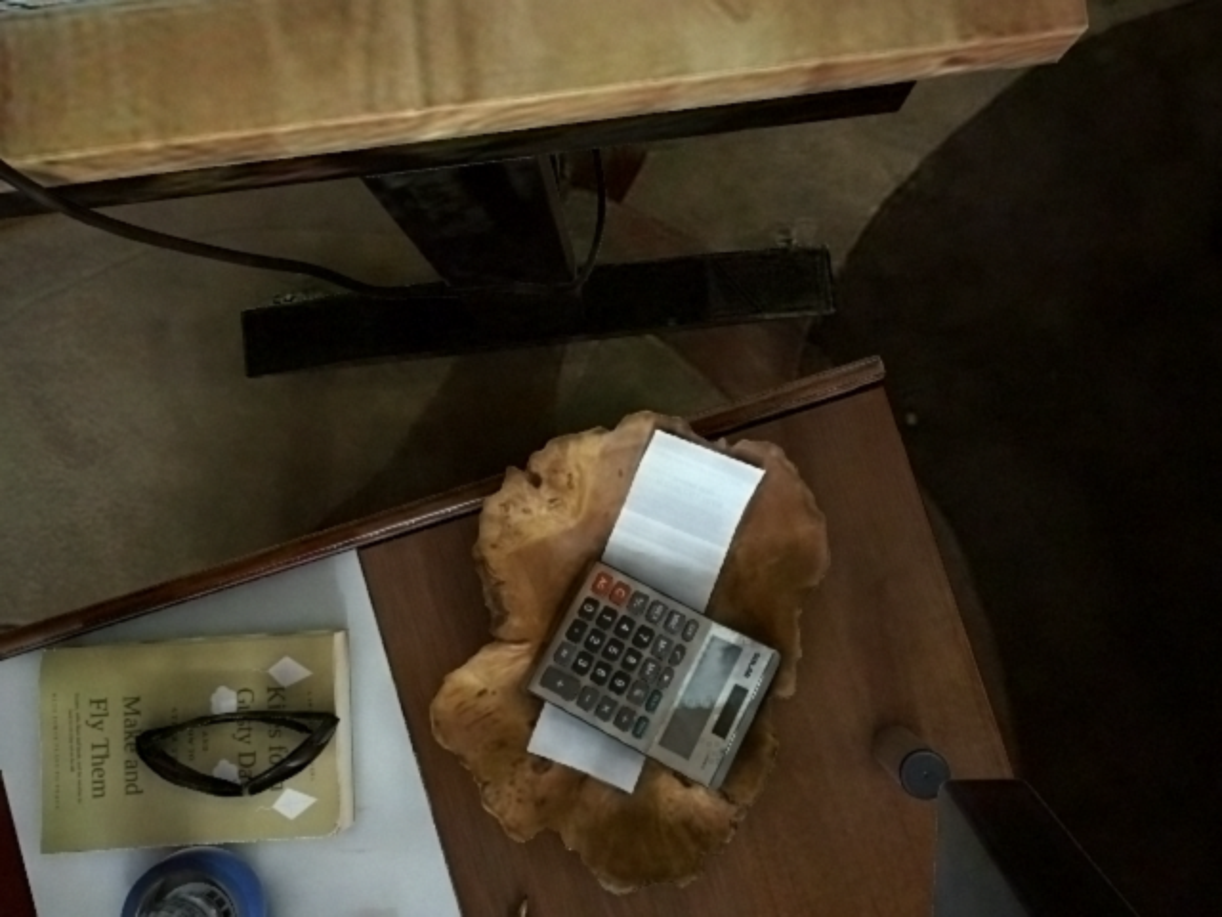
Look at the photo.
The longest side of the grey calculator at [682, 700] is approximately 14.2 centimetres.
A straight line from the wooden dish at [587, 469] to the grey calculator at [682, 700] would be 16.7 centimetres long.
The grey calculator at [682, 700] has a width of 10.0 centimetres.
